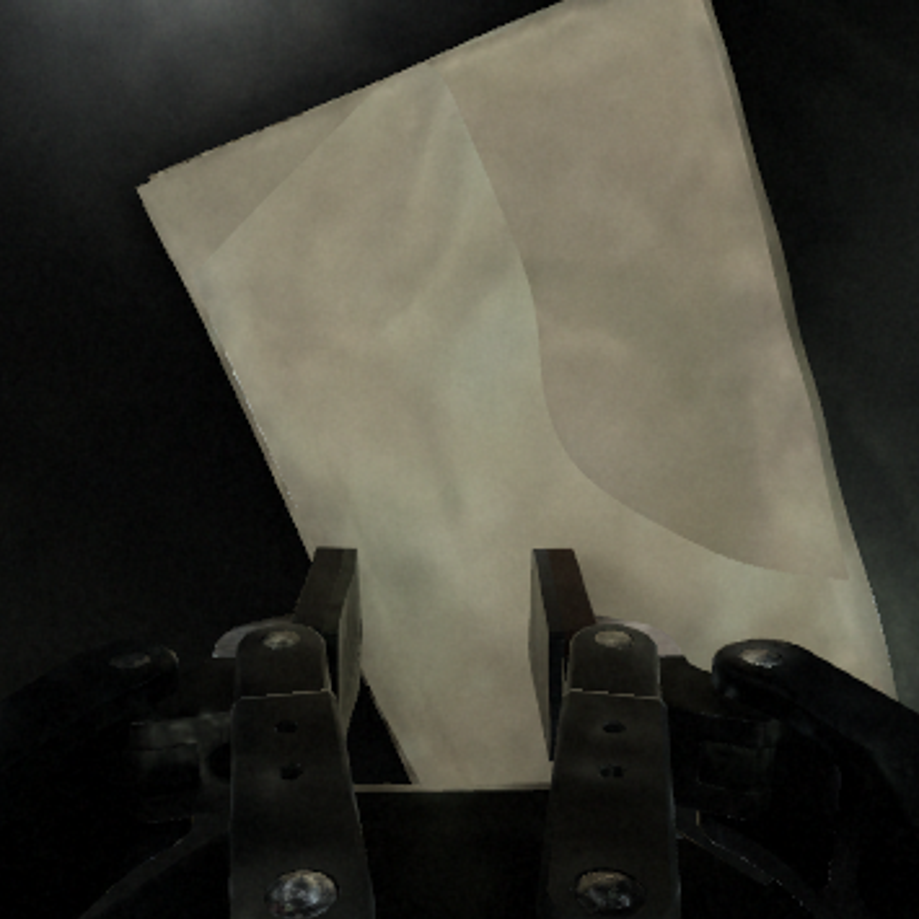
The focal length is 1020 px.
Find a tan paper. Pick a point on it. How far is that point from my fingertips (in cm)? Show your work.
Where the fingertips would meet: pixel (447, 599), depth ~ 18.5 cm
Tan paper: pixel (645, 86), depth ~ 18.3 cm
Forward = object depth - fingertip depth = 18.3 - 18.5 = -0.2 cm
Right of the fingertips ~ 3.5 cm
Down from the fingertips ~ -9.2 cm
Straight-line distance = sqrt(forward**2 + right**2 + down**2) = sqrt((-0.2)**2 + 3.5**2 + (-9.2)**2) = 9.8 cm
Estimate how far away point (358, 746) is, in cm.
23.4
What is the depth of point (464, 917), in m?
0.091
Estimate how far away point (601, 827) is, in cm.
9.3
